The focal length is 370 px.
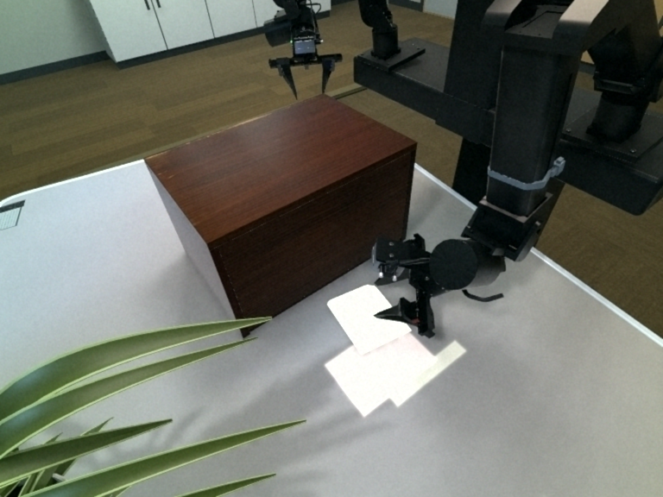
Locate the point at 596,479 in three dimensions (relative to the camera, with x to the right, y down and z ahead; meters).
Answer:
(0.309, 0.270, 0.438)

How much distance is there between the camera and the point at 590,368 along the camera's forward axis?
532 millimetres

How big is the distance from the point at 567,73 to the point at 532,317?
39.8 cm

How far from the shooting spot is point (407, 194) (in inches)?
25.51

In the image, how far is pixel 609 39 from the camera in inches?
15.25

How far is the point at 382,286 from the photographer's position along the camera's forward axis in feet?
2.149

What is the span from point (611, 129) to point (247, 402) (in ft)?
2.187

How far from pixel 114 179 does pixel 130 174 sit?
40 millimetres

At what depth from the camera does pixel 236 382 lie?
54.3 cm

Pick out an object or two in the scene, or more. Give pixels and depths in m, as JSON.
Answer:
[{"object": "green plant", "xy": [22, 415], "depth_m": 0.206}, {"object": "white card", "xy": [370, 334], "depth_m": 0.586}, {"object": "brown wooden drawer box", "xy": [290, 237], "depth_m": 0.528}]

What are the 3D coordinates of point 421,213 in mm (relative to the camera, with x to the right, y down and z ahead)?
(189, -73, 786)

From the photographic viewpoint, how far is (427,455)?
46.4cm

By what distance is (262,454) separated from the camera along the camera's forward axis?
474 mm

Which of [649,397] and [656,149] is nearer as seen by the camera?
[649,397]

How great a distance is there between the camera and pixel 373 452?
0.469 m

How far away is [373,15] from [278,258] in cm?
62.4

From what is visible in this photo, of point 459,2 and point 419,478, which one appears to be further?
point 459,2

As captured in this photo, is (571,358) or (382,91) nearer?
(571,358)
